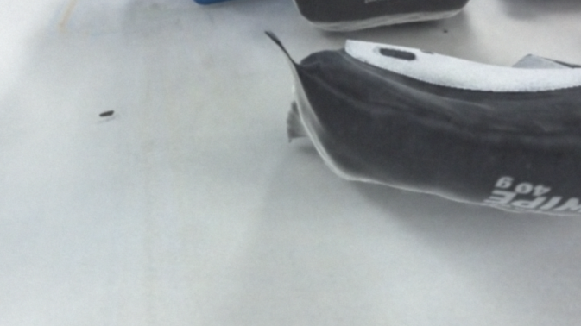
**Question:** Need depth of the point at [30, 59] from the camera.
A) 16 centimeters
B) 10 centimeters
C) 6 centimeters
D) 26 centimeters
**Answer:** D

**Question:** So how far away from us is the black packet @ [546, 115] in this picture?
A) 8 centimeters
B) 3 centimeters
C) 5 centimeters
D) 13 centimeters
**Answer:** A

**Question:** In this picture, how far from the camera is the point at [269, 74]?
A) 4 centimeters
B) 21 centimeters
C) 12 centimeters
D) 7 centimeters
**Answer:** B

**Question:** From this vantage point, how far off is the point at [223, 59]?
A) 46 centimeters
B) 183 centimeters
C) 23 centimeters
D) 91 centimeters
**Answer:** C

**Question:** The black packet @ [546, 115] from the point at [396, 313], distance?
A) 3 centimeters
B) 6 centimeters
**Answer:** B

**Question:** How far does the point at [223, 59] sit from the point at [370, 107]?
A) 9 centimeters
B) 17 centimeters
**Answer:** B

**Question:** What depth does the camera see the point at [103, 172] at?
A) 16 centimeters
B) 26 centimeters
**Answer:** A

